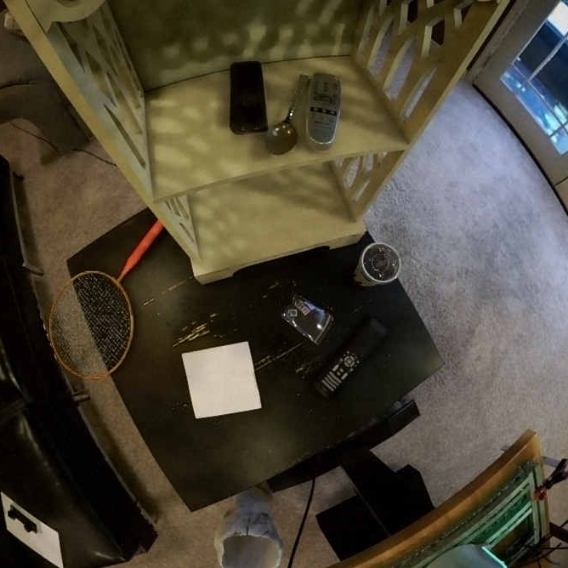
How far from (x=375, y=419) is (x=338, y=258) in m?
0.702

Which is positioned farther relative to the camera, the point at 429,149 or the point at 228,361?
the point at 429,149

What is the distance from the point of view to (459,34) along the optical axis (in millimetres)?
208

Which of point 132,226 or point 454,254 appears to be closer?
point 132,226

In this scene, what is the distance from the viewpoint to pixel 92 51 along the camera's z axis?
0.592 ft

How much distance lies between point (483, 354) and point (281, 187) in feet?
3.771

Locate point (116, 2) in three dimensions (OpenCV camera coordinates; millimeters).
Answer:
(-209, -358, 220)

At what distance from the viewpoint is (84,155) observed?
3.992 ft

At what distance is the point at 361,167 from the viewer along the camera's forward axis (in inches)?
22.40

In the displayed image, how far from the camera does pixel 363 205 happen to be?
621mm

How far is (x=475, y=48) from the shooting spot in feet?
0.671

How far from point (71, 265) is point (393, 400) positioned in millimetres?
969

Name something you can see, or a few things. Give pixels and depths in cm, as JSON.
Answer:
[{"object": "spoon", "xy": [286, 139], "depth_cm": 38.0}, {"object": "black slab", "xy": [241, 76], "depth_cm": 38.1}, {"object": "orange badminton racket", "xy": [155, 231], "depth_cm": 72.6}, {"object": "grey remote", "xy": [318, 99], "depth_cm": 37.3}, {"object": "paper", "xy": [213, 371], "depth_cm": 69.7}, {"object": "bluish-white open container", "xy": [259, 539], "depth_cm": 78.7}]

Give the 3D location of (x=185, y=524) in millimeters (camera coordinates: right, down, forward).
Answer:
(-400, 1002, 931)

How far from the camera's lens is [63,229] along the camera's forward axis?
1.135 metres

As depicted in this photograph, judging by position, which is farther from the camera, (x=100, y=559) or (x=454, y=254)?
(x=454, y=254)

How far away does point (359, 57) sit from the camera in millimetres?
412

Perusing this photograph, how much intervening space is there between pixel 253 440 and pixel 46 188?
154.0cm
